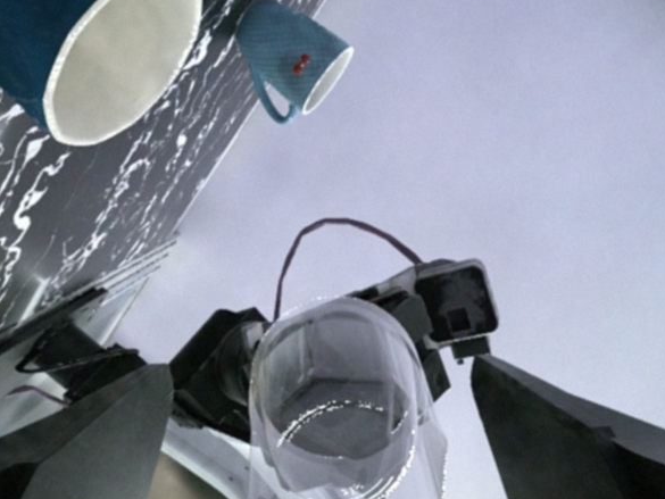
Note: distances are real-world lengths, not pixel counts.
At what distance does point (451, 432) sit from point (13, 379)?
26.81 inches

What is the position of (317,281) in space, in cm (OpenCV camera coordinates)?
(-2.6, 5.4, 89.7)

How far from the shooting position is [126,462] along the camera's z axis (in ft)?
0.382

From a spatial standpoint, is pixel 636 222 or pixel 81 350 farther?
pixel 636 222

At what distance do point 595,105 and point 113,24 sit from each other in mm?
686

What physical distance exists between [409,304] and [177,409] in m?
0.194

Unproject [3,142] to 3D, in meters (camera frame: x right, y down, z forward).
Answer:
(-0.217, -0.070, 0.342)

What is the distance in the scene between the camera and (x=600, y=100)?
2.398 feet

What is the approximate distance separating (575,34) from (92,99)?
68.8 centimetres

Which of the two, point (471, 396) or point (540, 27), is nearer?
point (540, 27)

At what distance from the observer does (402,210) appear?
832 mm

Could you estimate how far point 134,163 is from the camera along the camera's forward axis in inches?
21.39

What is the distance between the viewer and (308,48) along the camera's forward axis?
19.78 inches

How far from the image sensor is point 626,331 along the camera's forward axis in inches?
32.05

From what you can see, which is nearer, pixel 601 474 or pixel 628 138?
pixel 601 474

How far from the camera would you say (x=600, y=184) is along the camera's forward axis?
2.500 feet

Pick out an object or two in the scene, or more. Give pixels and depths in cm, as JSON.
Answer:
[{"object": "clear cup", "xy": [349, 464], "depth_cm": 12.1}, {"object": "light blue cup", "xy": [294, 43], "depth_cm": 50.3}]

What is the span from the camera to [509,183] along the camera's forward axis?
0.787 m
